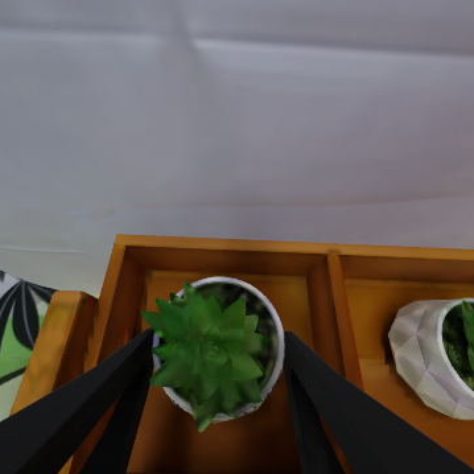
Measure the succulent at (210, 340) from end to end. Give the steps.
Physical size ≈ 5.3 cm
Endpoints: (189, 283), (240, 417)
Size in pixels = sqrt((240 - 189)^2 + (417 - 283)^2) = 143 px
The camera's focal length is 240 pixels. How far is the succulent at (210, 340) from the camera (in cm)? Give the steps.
Distance = focal length * physical size / size in pixels = 240 * 5.3 / 143 = 8.9 cm
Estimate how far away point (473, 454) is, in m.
0.137
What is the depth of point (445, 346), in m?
0.127
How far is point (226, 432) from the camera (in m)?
0.139
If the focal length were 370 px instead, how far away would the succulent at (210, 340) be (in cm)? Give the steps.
Distance = focal length * physical size / size in pixels = 370 * 5.3 / 143 = 13.7 cm
